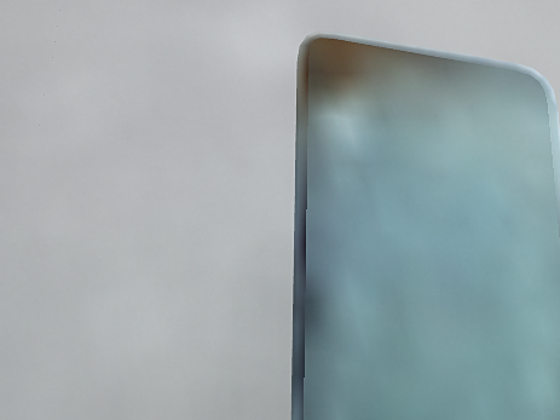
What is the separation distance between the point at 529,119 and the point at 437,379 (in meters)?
0.041

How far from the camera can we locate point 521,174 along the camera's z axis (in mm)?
113

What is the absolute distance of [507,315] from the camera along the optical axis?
11.0cm

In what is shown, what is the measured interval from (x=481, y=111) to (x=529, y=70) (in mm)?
10

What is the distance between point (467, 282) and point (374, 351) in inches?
0.66

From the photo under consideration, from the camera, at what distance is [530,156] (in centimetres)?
11.3

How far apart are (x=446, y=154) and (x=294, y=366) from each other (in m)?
0.038

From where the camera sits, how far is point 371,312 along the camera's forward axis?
11.2cm

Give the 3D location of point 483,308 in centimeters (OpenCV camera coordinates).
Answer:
(2.9, 1.4, 11.0)

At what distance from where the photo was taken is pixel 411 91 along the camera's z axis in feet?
0.383

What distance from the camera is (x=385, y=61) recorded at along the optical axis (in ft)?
0.387

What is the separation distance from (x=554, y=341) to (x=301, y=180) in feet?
0.143

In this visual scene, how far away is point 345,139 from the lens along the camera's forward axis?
4.59 inches

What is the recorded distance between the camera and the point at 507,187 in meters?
0.113

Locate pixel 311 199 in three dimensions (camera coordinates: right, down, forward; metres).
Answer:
(0.005, -0.002, 0.116)

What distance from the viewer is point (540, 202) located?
0.112m

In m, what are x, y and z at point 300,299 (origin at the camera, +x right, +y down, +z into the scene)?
(0.003, 0.013, 0.114)
